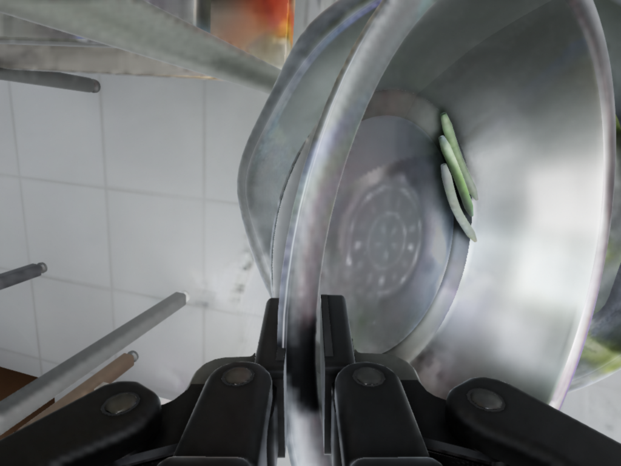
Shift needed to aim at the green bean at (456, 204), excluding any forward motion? 8.9 cm to the right; 1.2 cm up
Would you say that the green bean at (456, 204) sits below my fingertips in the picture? no
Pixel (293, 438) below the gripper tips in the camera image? yes
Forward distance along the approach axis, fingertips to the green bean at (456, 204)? ~12.8 cm
